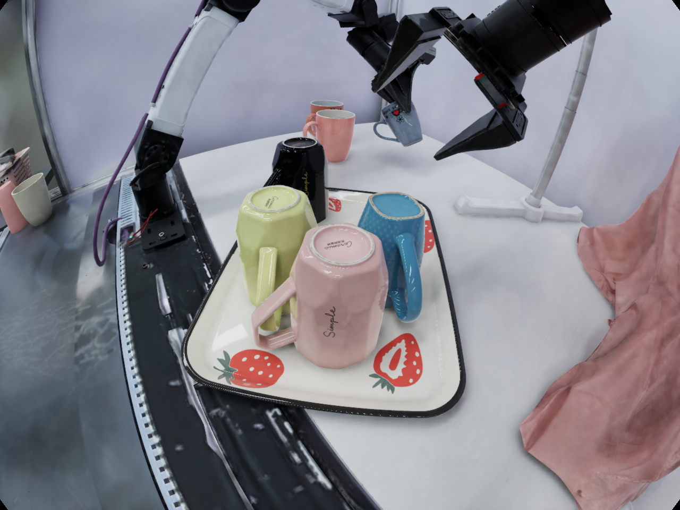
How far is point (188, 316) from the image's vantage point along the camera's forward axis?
27.8 cm

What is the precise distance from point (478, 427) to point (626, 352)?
20.3cm

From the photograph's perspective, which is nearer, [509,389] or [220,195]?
[509,389]

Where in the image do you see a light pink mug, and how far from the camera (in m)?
(322, 312), 0.198 m

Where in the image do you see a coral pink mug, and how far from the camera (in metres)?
(329, 128), 0.537 metres

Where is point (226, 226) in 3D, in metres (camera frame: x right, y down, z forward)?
(-0.171, -0.043, 0.408)

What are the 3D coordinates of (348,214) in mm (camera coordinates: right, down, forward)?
(13, -62, 439)

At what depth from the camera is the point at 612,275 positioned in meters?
0.357

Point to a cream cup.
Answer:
[32,207]

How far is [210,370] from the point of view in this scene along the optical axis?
0.758 feet

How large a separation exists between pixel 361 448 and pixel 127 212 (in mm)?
523

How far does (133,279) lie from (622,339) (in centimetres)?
62.5

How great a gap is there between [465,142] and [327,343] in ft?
0.664

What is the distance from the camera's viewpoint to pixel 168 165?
358 mm

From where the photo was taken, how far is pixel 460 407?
0.223 metres

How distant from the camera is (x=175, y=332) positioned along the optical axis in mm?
255

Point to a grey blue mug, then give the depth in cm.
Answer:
(401, 122), 51.3 cm

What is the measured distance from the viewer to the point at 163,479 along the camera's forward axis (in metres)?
0.151

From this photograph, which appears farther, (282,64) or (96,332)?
(282,64)

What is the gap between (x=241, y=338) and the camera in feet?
0.867

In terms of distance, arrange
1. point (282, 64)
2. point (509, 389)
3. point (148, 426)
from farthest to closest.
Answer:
point (282, 64)
point (509, 389)
point (148, 426)
